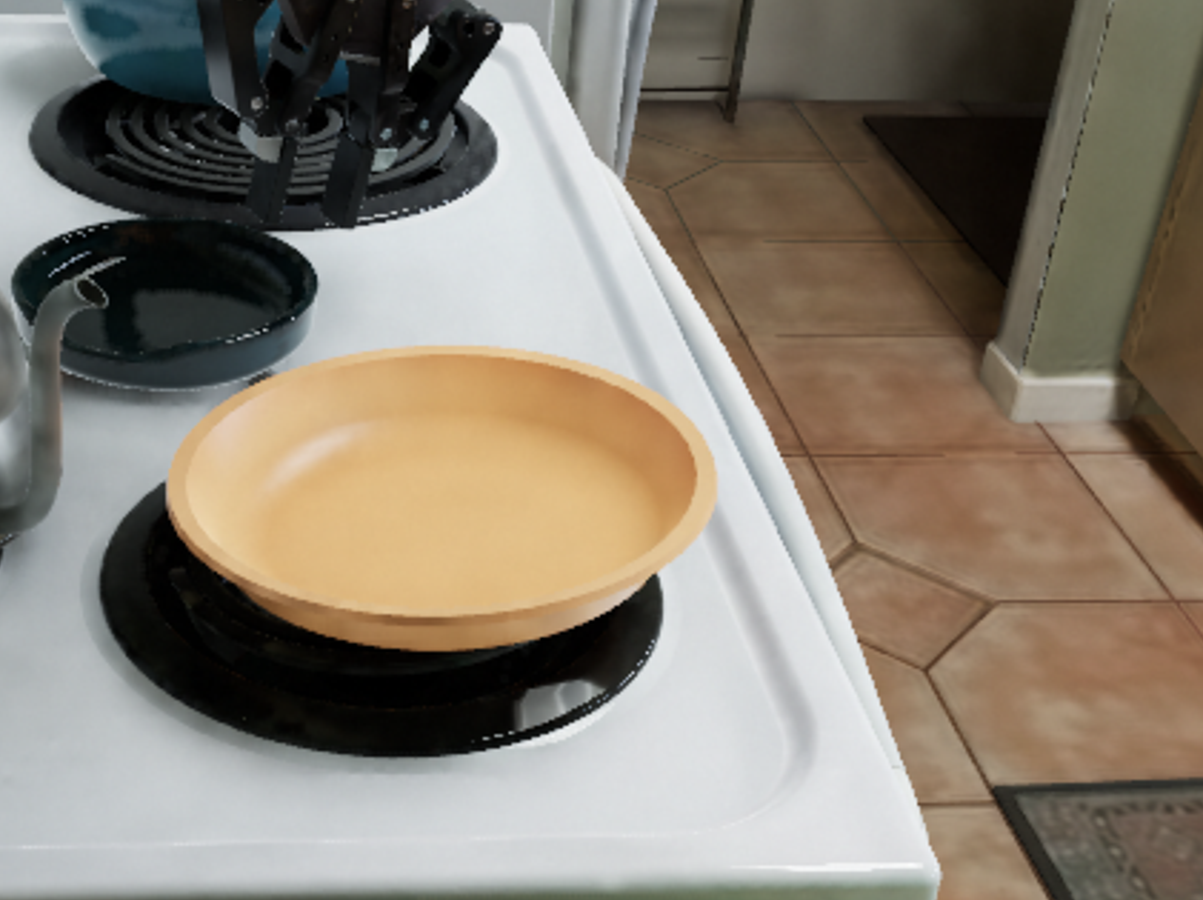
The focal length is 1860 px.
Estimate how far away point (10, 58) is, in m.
1.076
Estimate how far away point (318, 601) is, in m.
0.549
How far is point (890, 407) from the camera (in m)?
2.636
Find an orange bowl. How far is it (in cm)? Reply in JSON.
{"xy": [572, 470], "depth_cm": 66.2}
